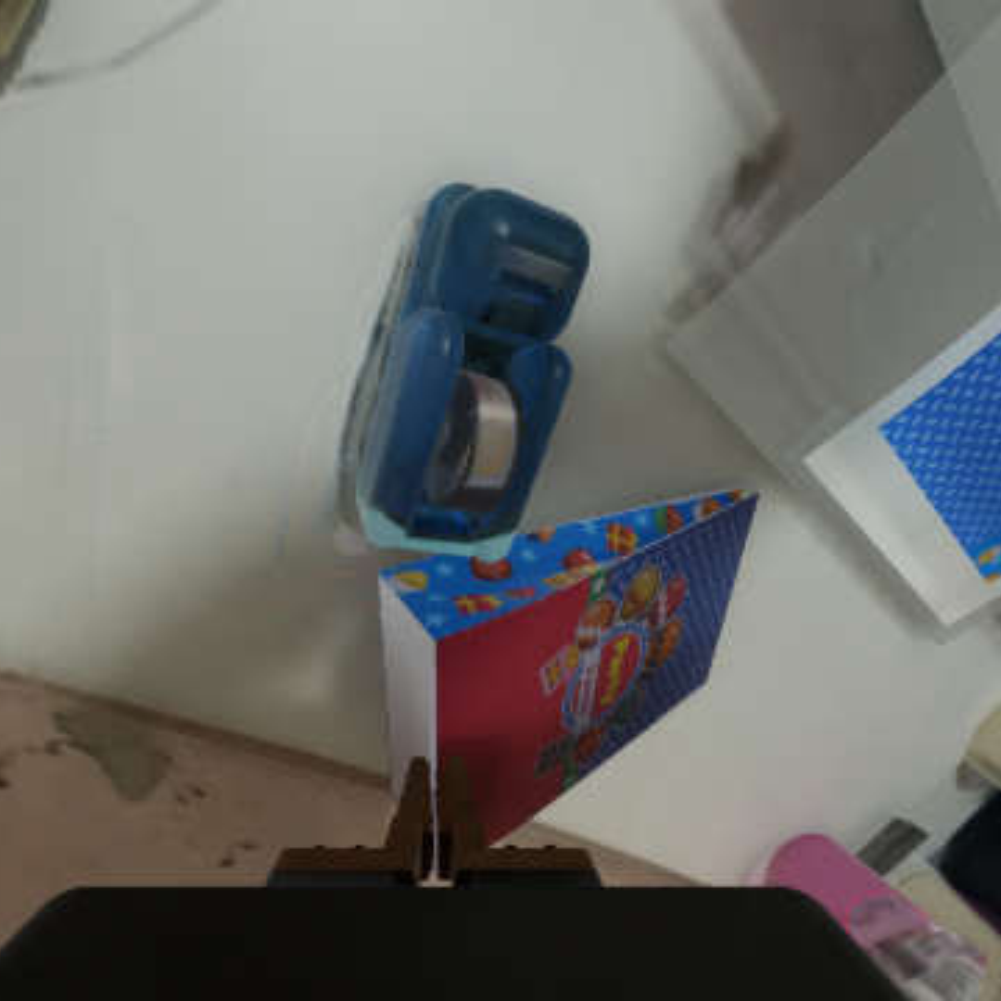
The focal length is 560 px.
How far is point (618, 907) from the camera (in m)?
0.09
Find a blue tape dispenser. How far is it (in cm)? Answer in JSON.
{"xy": [510, 268], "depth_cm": 15.6}
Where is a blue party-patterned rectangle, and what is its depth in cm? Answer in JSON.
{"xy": [980, 524], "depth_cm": 30.6}
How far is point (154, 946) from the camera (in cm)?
8.3
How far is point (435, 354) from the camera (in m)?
0.16
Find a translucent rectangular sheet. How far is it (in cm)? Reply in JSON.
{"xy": [860, 326], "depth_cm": 22.7}
